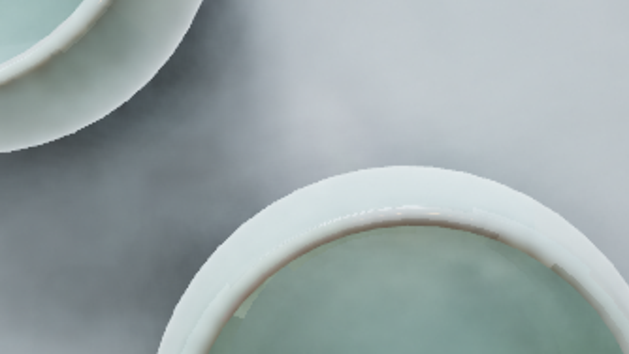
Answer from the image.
Measured from the camera, the point at (552, 68) is 15 cm away.
Relative to the camera, the point at (159, 98) sits at a depth of 15 cm.
The point at (426, 95) lies at roughly 15 cm from the camera.
